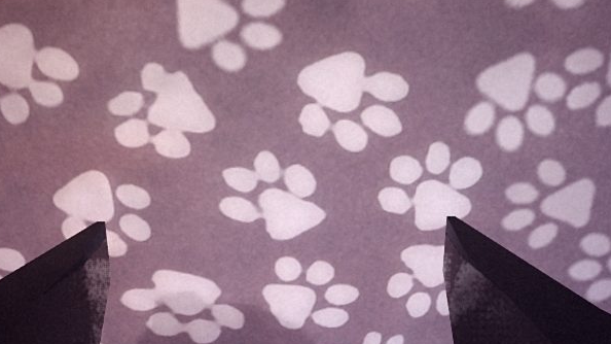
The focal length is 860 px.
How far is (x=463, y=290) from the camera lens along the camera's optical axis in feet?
0.41

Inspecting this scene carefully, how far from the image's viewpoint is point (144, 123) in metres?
0.25

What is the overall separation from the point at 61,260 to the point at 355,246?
0.554 feet

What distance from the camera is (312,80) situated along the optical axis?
9.86 inches

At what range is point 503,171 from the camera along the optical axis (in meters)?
0.27

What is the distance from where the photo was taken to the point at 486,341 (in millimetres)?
116

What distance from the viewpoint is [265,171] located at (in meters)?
0.27

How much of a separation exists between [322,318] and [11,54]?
0.13 m

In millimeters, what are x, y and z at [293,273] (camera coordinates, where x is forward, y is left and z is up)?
(284, 4, -34)

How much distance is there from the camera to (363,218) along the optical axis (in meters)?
0.28

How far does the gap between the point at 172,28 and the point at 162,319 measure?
106 millimetres

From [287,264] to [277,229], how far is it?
14mm

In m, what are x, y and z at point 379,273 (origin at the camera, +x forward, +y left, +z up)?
(0.286, -0.024, -0.034)

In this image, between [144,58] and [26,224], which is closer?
[144,58]

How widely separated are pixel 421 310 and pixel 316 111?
0.279 feet

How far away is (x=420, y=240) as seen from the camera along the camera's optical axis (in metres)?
0.28

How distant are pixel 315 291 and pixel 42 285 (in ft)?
0.60

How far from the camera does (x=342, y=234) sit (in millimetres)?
277

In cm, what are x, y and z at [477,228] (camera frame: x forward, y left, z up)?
(27.9, -5.6, -1.8)

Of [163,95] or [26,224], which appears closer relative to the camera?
[163,95]

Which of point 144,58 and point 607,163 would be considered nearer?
point 144,58
